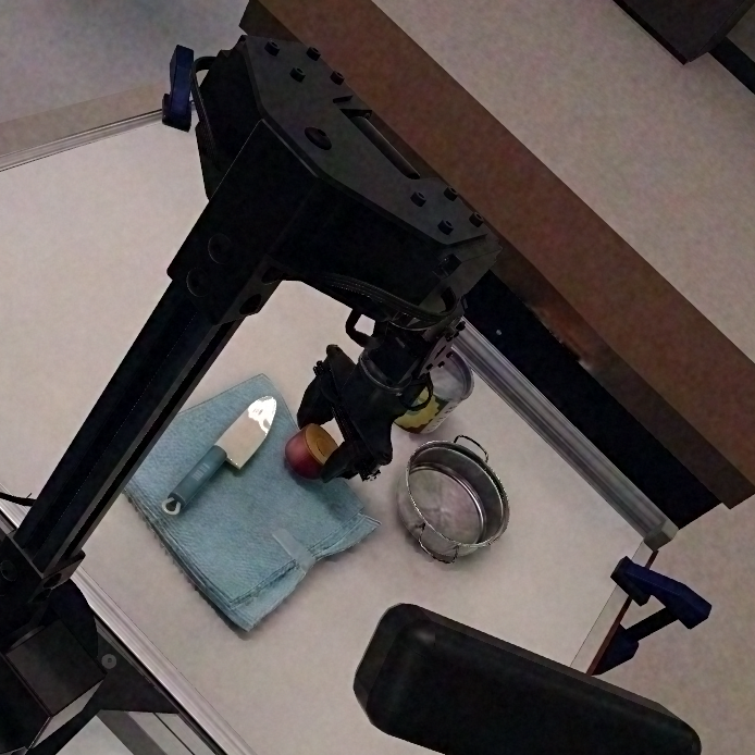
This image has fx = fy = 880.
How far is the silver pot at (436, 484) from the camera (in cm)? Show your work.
Physical size ~ 9.6 cm
Edge pixels: (423, 443), (476, 549)
Size in the image = sqrt((476 - 423)**2 + (549 - 443)**2) = 119 px
Depth = focal length * physical size / size in the image = 880 * 9.6 / 119 = 71.0 cm
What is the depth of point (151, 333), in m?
0.288
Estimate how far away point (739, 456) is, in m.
0.773
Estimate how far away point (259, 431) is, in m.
0.664
